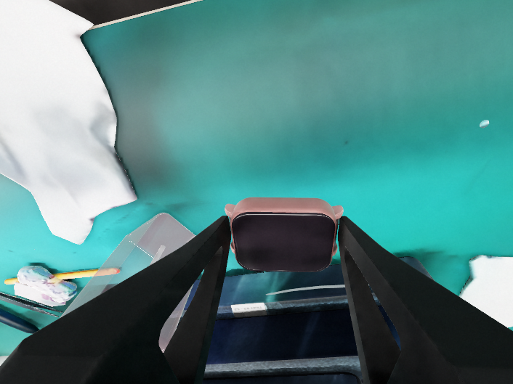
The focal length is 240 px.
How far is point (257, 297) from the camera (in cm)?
20.6
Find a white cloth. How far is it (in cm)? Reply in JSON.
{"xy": [8, 77], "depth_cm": 14.7}
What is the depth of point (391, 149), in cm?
16.7
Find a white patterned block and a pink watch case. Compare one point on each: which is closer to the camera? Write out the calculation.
White patterned block: at (39, 279), depth ≈ 23.8 cm
Pink watch case: at (260, 239), depth ≈ 10.5 cm
Depths: 10.5 < 23.8
Answer: pink watch case
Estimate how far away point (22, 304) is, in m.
0.274
